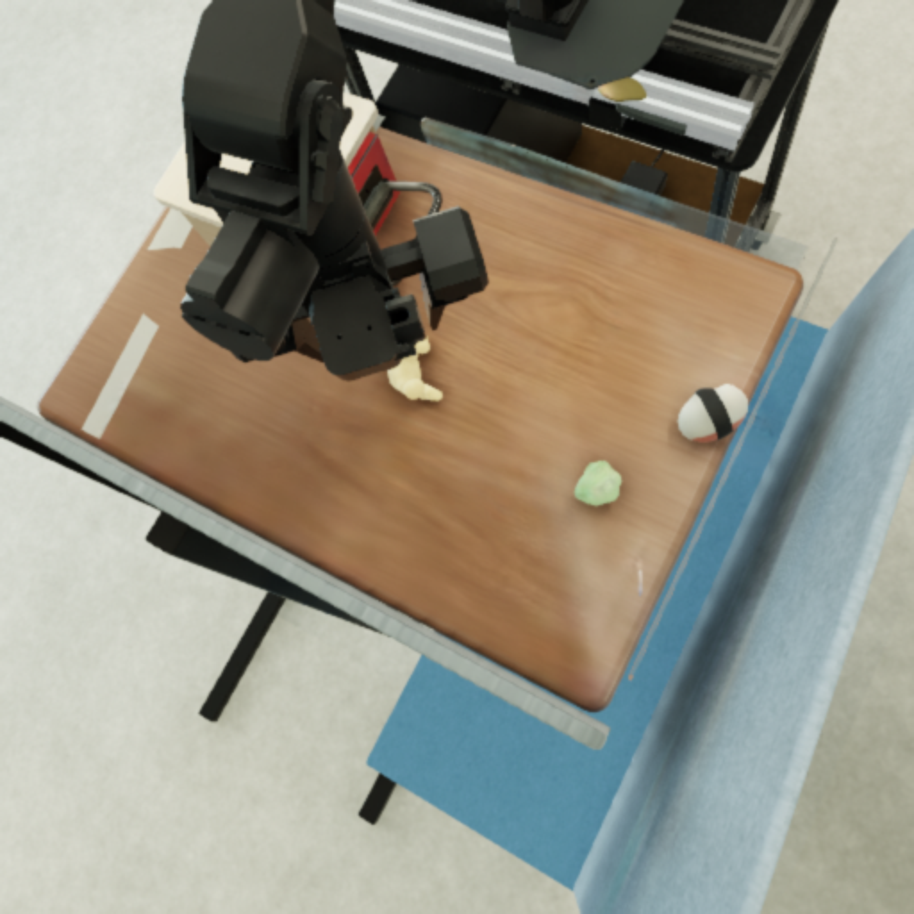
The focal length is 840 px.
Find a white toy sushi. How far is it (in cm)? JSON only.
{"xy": [702, 413], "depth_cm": 64.4}
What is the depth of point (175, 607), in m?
1.42
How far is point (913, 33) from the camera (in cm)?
149.8
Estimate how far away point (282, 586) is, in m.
0.61
